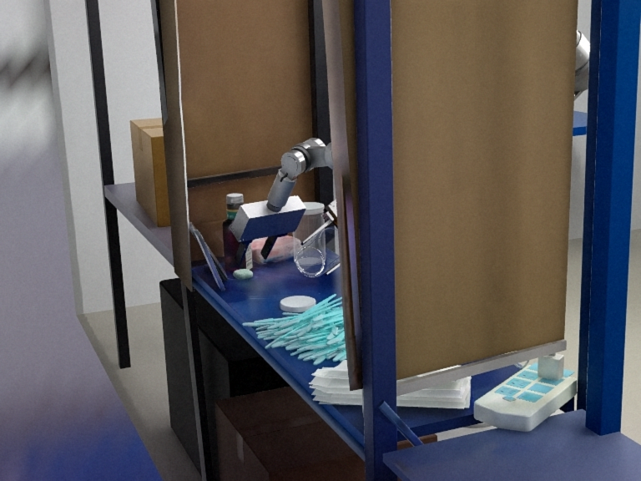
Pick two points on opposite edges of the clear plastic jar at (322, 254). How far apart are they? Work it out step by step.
Actual size ≈ 8.1 cm
Endpoints: (311, 238), (331, 267)
Size in the image = √((331 − 311)² + (267 − 238)²) = 35 px
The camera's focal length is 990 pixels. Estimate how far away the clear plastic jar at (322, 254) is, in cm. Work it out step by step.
Depth = focal length × actual size ÷ size in the image = 990 × 8.1 ÷ 35 = 229.1 cm
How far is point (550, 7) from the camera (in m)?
1.54
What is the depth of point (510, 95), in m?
1.55
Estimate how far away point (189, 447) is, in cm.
311.9
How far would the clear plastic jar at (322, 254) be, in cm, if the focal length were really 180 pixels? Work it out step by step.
Depth = focal length × actual size ÷ size in the image = 180 × 8.1 ÷ 35 = 41.7 cm
